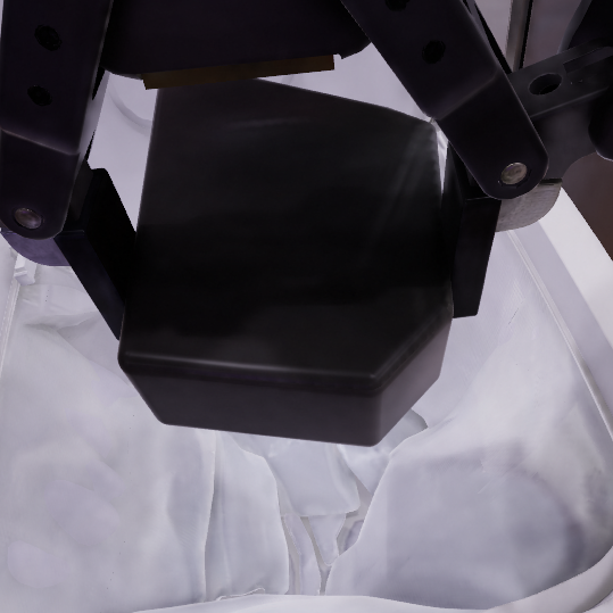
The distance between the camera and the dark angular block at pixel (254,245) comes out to 0.132 m.
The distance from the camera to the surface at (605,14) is 0.100 m.
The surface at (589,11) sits 0.100 m from the camera.
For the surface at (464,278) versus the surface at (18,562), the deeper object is the surface at (18,562).
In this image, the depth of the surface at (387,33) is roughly 0.076 m.
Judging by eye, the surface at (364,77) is 0.327 m from the camera.
